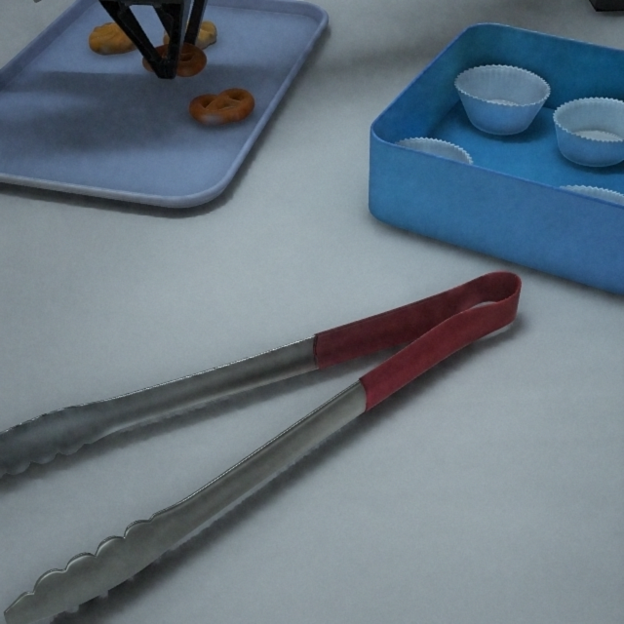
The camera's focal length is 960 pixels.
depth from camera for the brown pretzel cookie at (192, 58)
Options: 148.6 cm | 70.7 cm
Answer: 70.7 cm
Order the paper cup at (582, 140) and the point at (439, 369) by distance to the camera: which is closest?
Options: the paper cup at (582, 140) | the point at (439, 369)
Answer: the point at (439, 369)
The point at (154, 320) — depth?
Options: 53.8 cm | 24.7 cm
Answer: 53.8 cm
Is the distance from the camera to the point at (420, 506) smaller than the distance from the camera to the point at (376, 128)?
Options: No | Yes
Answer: Yes
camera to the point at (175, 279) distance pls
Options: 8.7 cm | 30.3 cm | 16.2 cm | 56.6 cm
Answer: 56.6 cm
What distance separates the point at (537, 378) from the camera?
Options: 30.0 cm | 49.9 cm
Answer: 49.9 cm
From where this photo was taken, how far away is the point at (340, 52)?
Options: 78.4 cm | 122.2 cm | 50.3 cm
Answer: 78.4 cm
